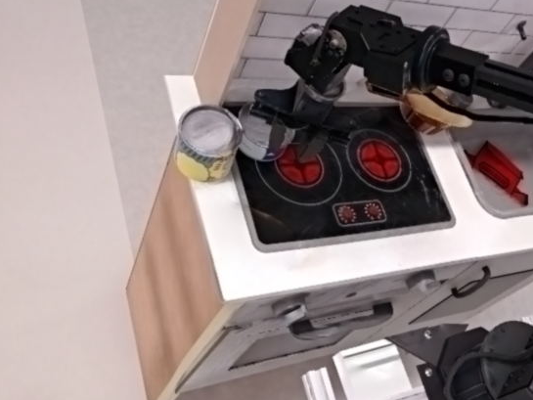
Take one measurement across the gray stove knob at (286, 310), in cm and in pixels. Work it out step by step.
Actual size ≈ 3.9 cm
Opposite edges: (274, 317), (306, 301)
Apparent size = √((306 - 274)² + (317 - 301)²) = 36 px
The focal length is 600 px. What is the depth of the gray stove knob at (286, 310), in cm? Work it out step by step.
Depth = focal length × actual size / apparent size = 600 × 3.9 / 36 = 65.0 cm
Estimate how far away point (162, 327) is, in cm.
97.8
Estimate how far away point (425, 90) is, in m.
0.446
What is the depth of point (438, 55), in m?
0.425
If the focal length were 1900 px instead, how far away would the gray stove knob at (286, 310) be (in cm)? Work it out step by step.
Depth = focal length × actual size / apparent size = 1900 × 3.9 / 36 = 205.8 cm
